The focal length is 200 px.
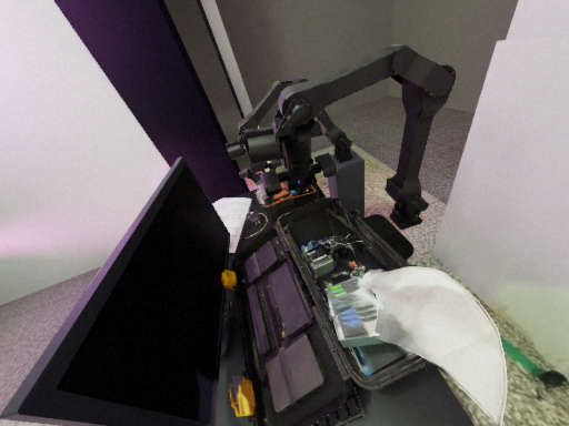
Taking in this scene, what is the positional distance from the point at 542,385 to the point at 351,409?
1.062 m

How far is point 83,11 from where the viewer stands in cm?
112.3

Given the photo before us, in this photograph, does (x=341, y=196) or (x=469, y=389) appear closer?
(x=469, y=389)

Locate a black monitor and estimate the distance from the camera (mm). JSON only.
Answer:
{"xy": [163, 292], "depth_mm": 314}

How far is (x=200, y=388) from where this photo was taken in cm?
33.1

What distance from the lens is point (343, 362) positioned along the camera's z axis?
0.287m

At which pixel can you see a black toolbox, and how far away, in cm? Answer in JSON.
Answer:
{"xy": [272, 305], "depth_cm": 46.5}

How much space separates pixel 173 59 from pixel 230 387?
1.424 metres

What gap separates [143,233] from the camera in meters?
0.306

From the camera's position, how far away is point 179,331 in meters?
0.322

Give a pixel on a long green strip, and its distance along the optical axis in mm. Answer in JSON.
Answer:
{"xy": [536, 373], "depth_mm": 815}

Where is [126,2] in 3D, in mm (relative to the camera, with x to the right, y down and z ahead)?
(-766, -1018, 988)

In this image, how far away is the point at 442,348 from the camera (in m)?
0.259

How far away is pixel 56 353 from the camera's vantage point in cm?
16.9

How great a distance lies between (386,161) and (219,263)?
235.3 cm

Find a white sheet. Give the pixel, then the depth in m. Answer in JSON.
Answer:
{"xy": [410, 323], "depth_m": 0.293}

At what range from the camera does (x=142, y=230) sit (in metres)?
0.306

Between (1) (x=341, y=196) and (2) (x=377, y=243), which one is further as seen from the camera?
(1) (x=341, y=196)

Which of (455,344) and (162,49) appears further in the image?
(162,49)

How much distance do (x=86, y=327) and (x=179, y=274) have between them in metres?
0.169

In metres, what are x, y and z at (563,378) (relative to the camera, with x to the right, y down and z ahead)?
(1.063, 0.632, 0.777)
